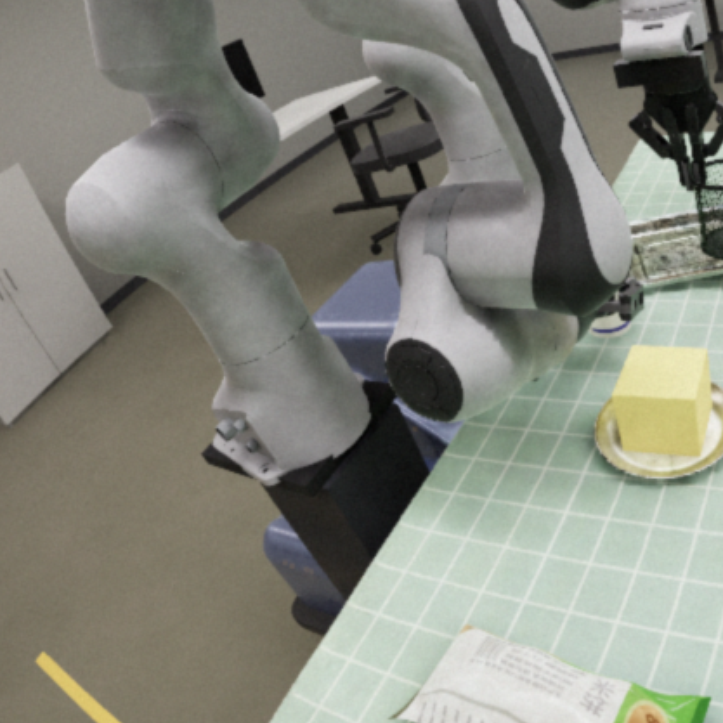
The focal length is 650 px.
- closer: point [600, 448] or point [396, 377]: point [396, 377]
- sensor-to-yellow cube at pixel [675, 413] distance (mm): 489
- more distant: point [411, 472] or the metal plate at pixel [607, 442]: point [411, 472]
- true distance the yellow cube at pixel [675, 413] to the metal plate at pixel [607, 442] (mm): 87
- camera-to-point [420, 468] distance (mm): 800
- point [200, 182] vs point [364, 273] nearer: point [200, 182]
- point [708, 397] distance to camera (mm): 521
